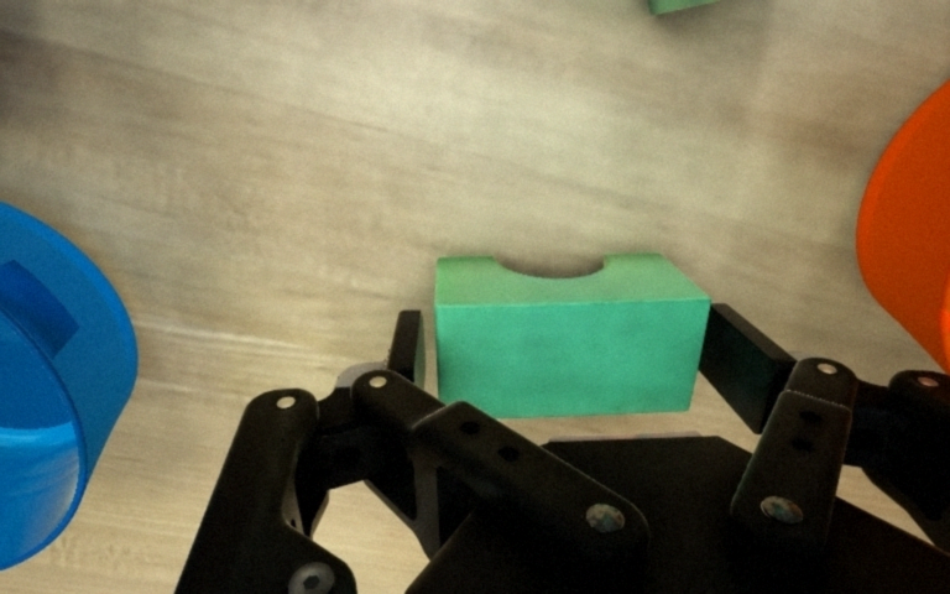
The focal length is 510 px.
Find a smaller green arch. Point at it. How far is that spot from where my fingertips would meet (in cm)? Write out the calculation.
Where the fingertips would meet: at (553, 314), depth ≈ 17.2 cm
Smaller green arch: at (645, 323), depth ≈ 13.9 cm
Forward = object depth - fingertip depth = 13.9 - 17.2 = -3.3 cm
Right of the fingertips ≈ 2.0 cm
Down from the fingertips ≈ 0.1 cm
Distance = sqrt(forward^2 + right^2 + down^2) = sqrt((-3.3)^2 + 2.0^2 + 0.1^2) = 3.9 cm
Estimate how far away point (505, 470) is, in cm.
8.1
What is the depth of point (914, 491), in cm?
11.1
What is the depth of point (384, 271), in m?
0.171
